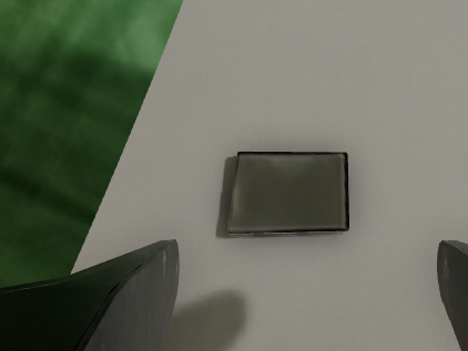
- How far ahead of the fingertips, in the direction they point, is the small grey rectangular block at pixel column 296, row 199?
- 3.2 cm
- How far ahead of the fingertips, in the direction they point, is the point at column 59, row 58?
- 32.7 cm
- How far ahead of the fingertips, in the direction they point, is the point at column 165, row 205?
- 3.6 cm
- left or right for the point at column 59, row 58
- left
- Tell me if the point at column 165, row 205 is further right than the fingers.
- no
